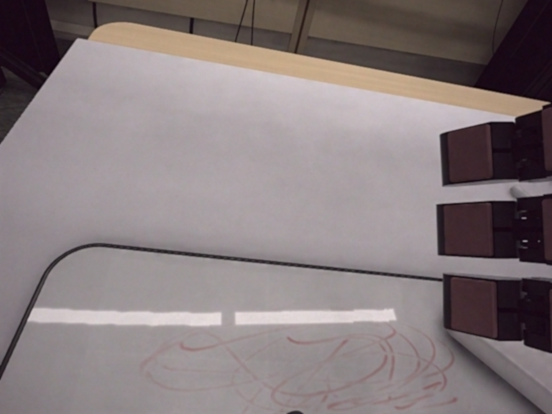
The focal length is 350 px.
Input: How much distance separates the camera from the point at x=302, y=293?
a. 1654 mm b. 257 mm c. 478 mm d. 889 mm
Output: b
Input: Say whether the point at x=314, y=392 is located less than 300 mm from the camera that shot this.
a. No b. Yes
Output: b
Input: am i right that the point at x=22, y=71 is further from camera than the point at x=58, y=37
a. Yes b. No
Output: b
